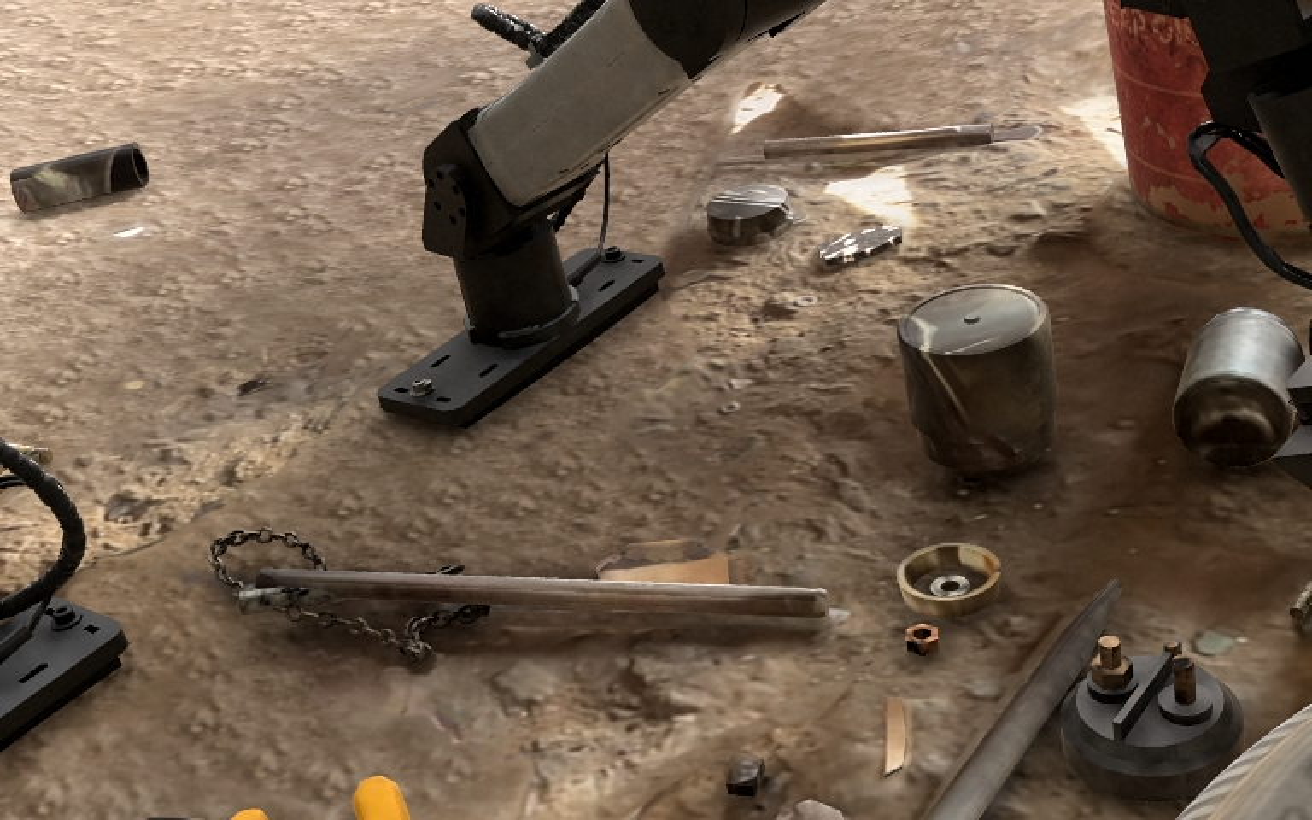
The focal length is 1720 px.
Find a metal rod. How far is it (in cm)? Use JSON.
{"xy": [460, 590], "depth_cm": 79.0}
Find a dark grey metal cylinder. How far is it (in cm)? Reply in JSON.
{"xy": [984, 421], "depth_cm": 79.7}
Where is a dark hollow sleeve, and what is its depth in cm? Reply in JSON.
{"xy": [87, 168], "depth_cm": 147.4}
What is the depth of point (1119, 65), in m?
0.996
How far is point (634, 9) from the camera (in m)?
0.755
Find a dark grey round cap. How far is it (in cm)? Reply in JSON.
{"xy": [1171, 738], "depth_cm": 60.7}
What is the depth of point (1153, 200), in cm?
101.2
